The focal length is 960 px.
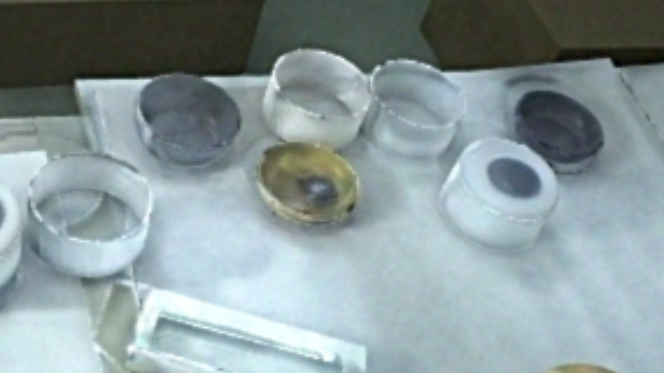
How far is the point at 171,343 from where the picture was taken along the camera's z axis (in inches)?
41.74

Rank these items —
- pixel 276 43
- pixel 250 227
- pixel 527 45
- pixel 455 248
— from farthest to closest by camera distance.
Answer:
pixel 276 43, pixel 527 45, pixel 455 248, pixel 250 227

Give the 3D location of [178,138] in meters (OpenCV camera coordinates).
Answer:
(-0.207, -0.064, 1.281)

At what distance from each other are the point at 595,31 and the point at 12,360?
4.339ft

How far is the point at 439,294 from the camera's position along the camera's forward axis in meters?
1.230

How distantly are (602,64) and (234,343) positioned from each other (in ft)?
3.037

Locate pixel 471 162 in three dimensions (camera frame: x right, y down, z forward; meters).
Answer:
(0.184, -0.031, 1.299)

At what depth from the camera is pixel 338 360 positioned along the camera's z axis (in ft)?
3.622

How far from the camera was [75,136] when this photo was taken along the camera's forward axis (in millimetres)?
1241

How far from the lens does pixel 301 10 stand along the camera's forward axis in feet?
7.194

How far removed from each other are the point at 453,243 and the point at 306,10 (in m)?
1.038

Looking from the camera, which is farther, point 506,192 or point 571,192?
point 571,192

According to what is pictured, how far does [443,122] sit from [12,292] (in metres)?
0.708

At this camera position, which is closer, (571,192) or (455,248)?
(455,248)

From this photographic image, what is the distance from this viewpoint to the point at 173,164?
1.229 meters

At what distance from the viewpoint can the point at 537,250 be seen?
133.9 centimetres

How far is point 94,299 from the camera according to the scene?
3.530 ft
